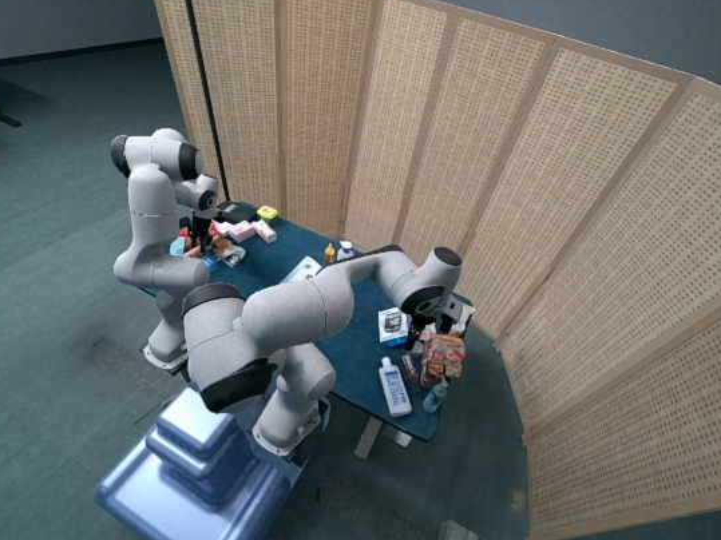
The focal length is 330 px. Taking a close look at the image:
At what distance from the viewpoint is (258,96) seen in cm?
195.8

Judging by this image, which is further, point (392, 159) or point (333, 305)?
point (392, 159)

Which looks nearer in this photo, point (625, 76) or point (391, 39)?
point (625, 76)

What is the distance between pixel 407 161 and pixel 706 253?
4.916ft

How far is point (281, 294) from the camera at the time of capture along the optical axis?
513 mm

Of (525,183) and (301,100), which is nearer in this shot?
(525,183)

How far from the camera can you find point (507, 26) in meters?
1.422

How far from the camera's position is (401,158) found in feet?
6.914

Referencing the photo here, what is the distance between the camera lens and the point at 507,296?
80.18 inches

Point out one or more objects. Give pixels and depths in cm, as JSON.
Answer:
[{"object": "white bottle", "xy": [396, 397], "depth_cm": 114.0}, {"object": "black zip case", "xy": [233, 211], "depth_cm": 173.9}]

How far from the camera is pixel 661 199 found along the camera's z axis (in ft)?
3.882

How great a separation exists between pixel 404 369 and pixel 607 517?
0.872 metres

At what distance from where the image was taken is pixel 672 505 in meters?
0.905

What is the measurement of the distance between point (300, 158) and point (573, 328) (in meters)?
1.935

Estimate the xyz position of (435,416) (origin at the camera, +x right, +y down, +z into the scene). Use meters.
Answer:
(0.268, 0.521, 1.144)

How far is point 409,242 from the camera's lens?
2435 mm

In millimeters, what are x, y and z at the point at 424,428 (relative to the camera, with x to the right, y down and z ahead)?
(223, 547, 1110)

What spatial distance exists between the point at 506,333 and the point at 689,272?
3.892 ft
